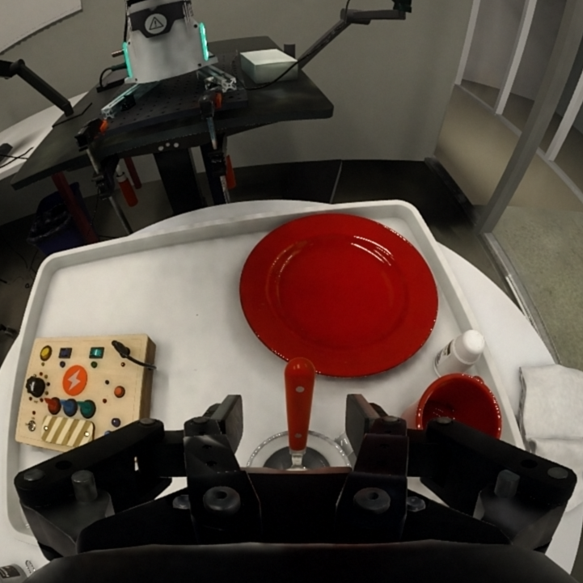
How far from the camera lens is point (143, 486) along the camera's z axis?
79 mm

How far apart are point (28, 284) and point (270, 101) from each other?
175.9 cm

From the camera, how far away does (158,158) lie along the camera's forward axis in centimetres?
50.3

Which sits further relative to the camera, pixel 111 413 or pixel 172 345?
pixel 172 345

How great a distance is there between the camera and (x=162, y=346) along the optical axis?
353 mm

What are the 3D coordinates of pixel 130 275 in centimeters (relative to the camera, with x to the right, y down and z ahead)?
(-24.3, -2.5, 41.9)

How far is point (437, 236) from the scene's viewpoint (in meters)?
1.488

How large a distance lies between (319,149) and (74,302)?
1.762 metres

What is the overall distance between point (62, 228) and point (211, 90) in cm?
108.1

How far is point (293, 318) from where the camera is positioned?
372 mm

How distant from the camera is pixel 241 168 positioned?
182.4cm

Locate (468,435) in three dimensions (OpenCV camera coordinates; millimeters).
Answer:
(55, 44, 77)

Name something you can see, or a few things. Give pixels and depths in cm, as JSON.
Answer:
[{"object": "spoon", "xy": [302, 382], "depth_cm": 16.4}, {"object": "red plate", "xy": [341, 268], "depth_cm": 41.6}, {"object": "small white bottle", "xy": [466, 357], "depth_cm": 27.9}]

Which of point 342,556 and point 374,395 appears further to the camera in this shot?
point 374,395

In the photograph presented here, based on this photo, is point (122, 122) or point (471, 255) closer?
point (122, 122)

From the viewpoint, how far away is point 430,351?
0.346 metres

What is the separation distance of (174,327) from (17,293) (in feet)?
5.735

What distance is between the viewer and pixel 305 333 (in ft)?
1.180
